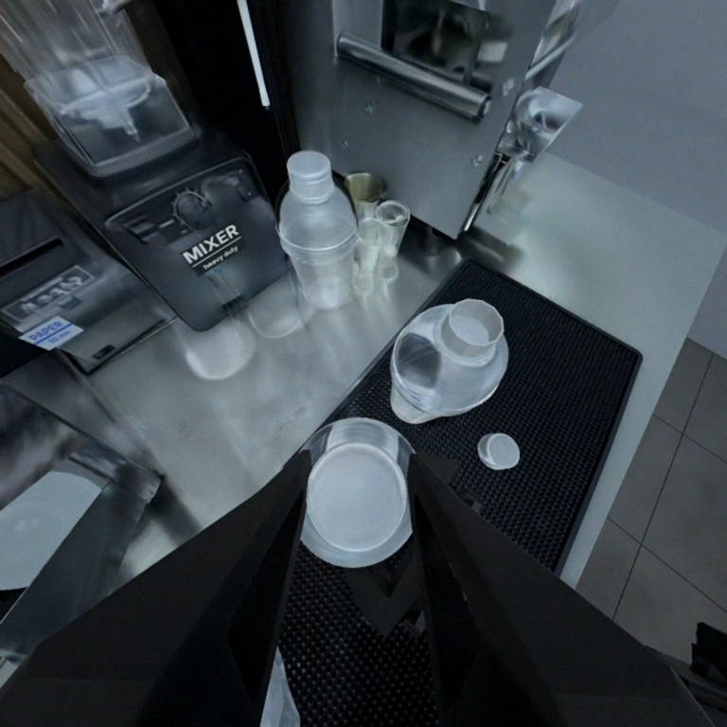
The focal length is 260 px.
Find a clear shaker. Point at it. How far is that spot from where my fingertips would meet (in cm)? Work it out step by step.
Where the fingertips would meet: at (359, 465), depth ≈ 10.8 cm
Clear shaker: at (326, 244), depth ≈ 27.9 cm
Ahead = object depth − fingertip depth = 27.9 − 10.8 = 17.1 cm
Right of the fingertips ≈ -3.9 cm
Down from the fingertips ≈ -17.2 cm
Distance = √(ahead² + right² + down²) = √(17.1² + (-3.9)² + (-17.2)²) = 24.6 cm
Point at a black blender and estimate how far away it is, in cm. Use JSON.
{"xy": [149, 215], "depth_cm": 25.3}
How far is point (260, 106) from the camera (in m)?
0.345
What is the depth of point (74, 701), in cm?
2.9
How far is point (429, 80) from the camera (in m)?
0.269
